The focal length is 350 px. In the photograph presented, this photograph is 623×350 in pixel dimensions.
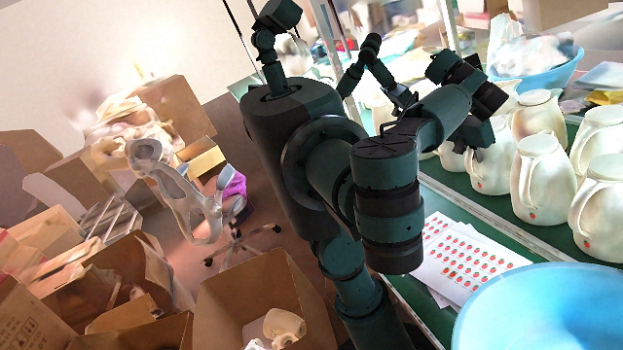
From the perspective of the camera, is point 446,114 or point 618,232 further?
point 618,232

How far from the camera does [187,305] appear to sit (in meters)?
2.054

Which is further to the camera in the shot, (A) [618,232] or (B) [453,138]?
(B) [453,138]

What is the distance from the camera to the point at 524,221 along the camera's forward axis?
94.4 cm

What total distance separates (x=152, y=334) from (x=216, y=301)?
329 millimetres

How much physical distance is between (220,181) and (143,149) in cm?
48.2

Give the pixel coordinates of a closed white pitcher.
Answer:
(536, 177)

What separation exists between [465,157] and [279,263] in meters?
1.151

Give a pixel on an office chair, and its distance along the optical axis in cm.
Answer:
[172,180], 204.3 cm

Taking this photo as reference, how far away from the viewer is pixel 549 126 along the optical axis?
1.035 metres

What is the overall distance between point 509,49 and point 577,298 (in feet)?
3.694

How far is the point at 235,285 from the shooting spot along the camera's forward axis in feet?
6.088

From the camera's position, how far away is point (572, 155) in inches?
34.43

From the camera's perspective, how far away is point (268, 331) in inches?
69.56

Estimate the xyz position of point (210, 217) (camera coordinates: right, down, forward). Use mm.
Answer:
(-602, 253, 2098)

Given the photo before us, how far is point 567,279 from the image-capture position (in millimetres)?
653

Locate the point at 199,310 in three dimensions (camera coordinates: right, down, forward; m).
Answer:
(-0.524, 0.633, 1.639)

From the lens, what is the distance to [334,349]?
158.6cm

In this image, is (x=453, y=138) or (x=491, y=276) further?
(x=453, y=138)
